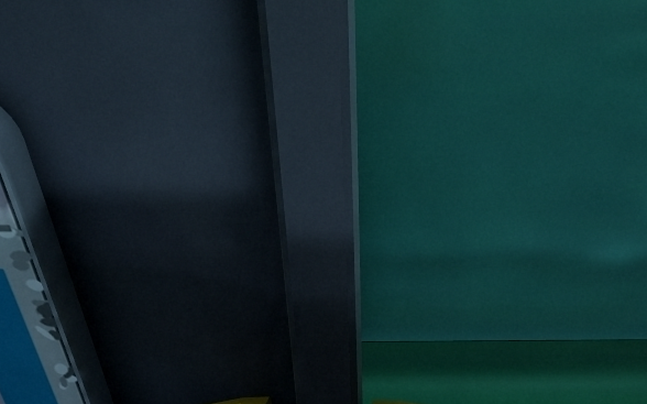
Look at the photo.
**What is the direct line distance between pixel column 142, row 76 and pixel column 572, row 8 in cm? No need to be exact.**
Approx. 9 cm.

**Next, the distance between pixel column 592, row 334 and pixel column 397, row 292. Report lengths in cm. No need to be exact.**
Approx. 5 cm.

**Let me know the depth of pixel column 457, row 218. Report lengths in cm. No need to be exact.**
Approx. 21 cm.

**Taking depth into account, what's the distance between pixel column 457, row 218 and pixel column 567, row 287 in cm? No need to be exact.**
Approx. 3 cm.

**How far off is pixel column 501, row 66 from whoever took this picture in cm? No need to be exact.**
Approx. 19 cm.

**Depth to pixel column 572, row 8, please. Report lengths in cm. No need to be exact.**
Approx. 18 cm.

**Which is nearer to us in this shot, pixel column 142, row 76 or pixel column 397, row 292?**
Pixel column 142, row 76.

